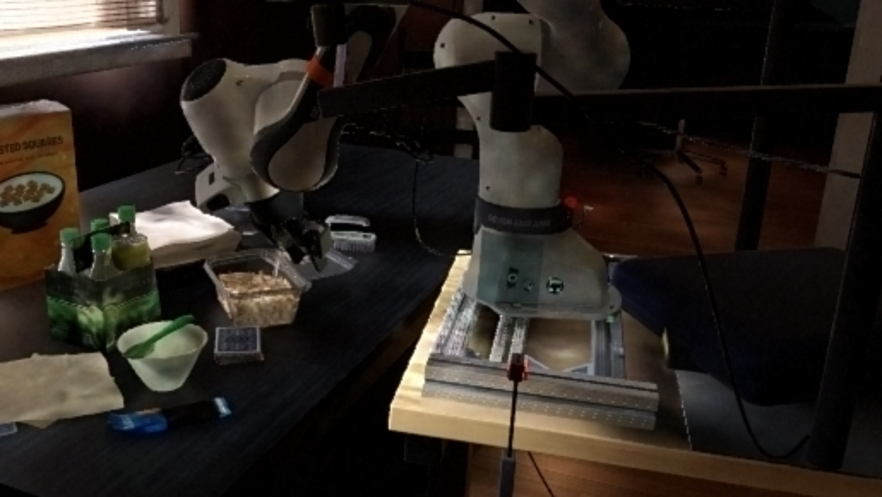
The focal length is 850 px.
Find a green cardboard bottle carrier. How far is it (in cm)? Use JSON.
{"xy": [129, 297], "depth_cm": 123.3}
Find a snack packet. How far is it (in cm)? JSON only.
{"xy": [216, 410], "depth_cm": 105.5}
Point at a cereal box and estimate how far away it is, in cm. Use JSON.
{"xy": [35, 182], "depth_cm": 144.3}
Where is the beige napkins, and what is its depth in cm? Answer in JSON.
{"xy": [52, 396], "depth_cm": 108.1}
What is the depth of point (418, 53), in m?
3.02
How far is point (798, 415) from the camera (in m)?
1.00
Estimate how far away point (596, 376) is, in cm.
100.9
